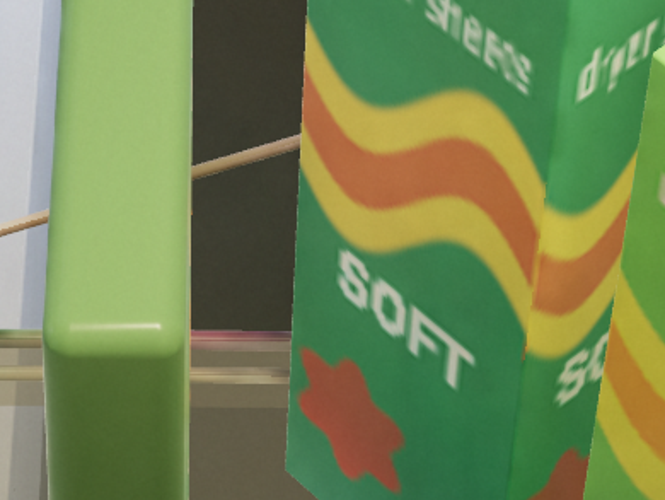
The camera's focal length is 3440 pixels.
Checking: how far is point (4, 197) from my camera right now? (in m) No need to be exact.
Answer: 1.18
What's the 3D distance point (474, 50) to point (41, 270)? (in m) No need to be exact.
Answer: 0.63
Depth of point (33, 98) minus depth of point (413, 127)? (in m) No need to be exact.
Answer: 0.51
